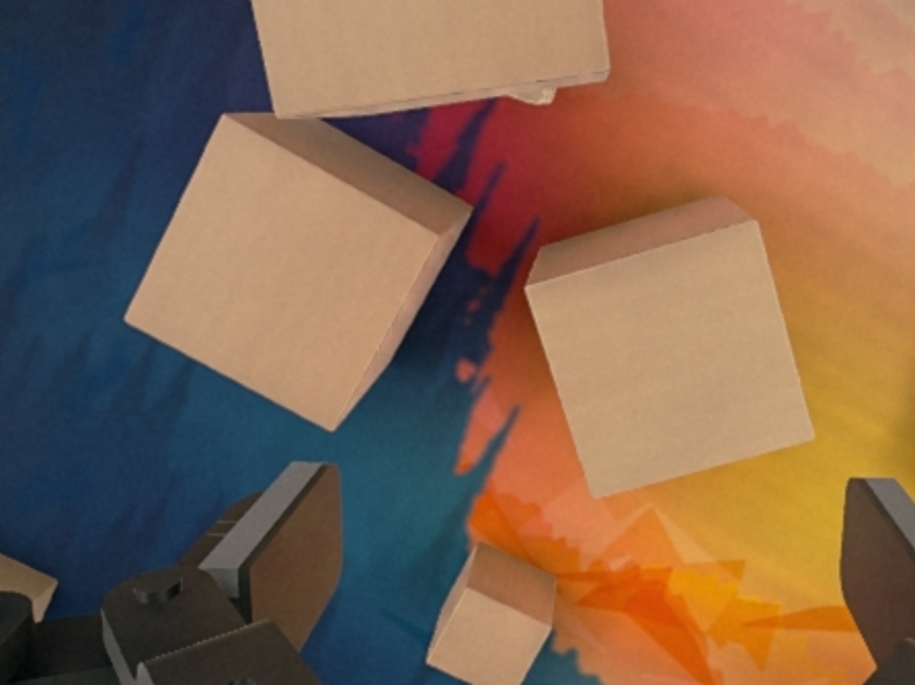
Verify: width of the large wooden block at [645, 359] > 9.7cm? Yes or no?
no
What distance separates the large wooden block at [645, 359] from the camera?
about 21.7cm
